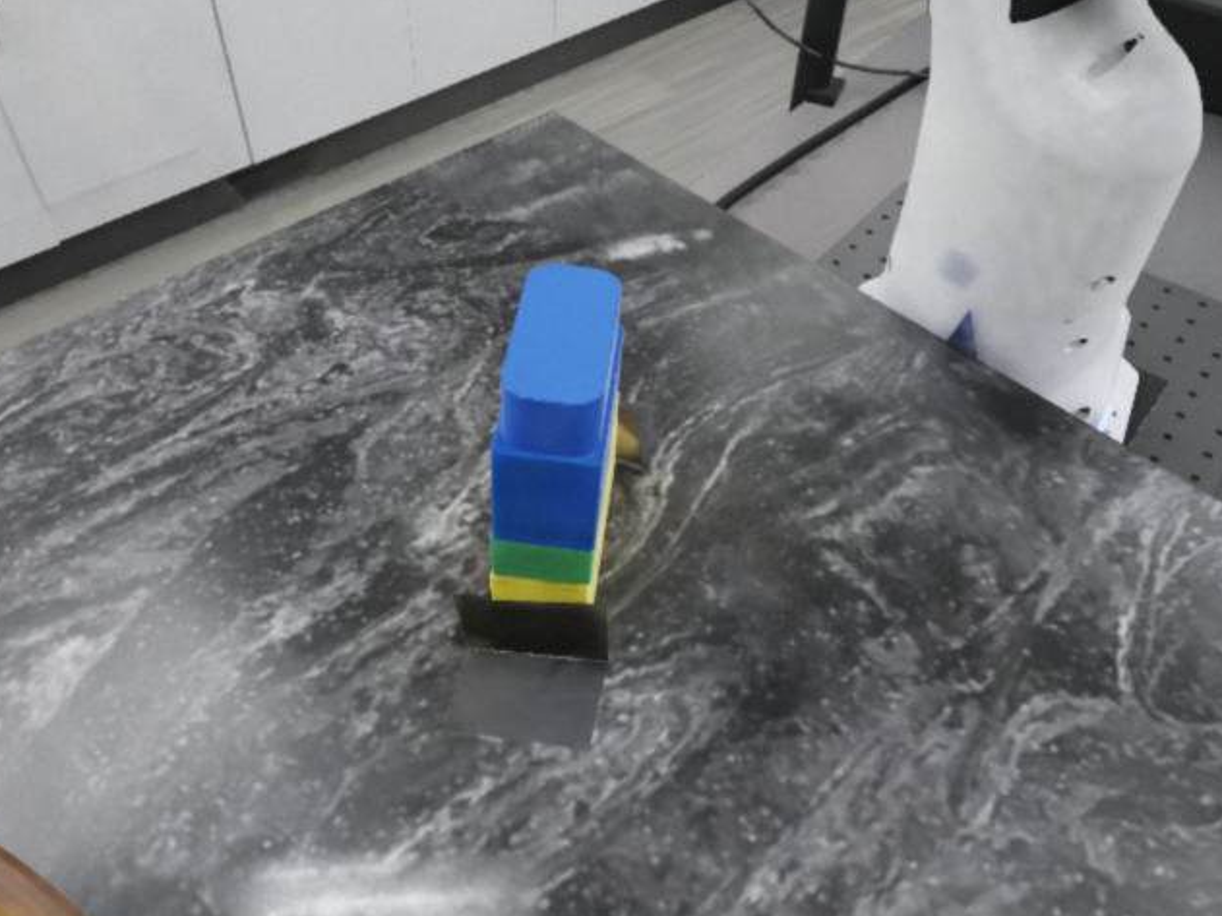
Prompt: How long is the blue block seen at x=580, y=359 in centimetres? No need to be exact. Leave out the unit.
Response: 8

